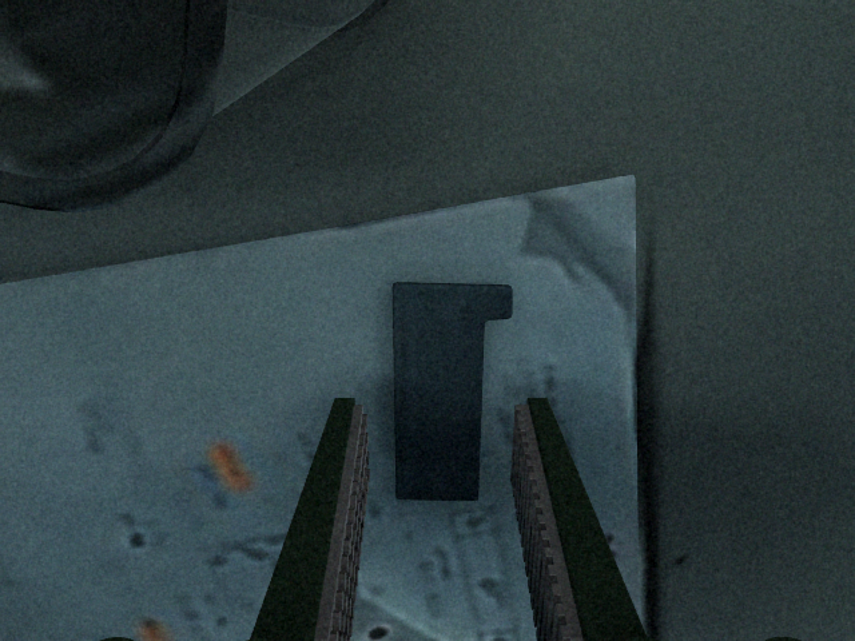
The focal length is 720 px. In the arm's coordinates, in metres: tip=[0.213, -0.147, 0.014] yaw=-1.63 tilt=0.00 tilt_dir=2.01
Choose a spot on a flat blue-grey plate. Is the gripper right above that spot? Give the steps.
Flat blue-grey plate: at (429, 469)
Where the gripper would land: (440, 406)
Gap right in the image ~ -0.003 m
Gap up in the image ~ -0.020 m
Image right, in the arm's axes = (cos(yaw), sin(yaw)) = (cos(-1.63), sin(-1.63)) = (-0.059, -0.998)
Image up, in the arm's axes = (-sin(yaw), cos(yaw)) = (0.998, -0.059)
Move = gap right * image right + gap up * image up = -0.003 * (-0.059, -0.998) + (-0.020) * (0.998, -0.059) = (-0.020, 0.004) m
Goal = tip + move = (0.213, -0.147) + (-0.020, 0.004) = (0.193, -0.143) m
Length of the move = sqrt((-0.020)**2 + 0.004**2) = 0.02040 m
Lined up (within 0.02 m)? 0.02040 >= 0.02, so no
